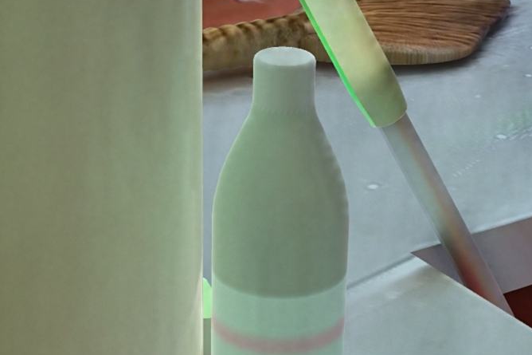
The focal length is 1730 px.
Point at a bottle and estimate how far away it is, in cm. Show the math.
Location: (291, 282)
Edges: (211, 275), (347, 276)
Span in pixels = √((347 - 211)² + (276 - 275)²) = 136 px
Actual span ≈ 6.3 cm
Depth = focal length × actual span / span in pixels = 1730 × 6.3 / 136 = 80.1 cm
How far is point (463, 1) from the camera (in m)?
1.534
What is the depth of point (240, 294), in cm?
79.9
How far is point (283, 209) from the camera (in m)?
0.779
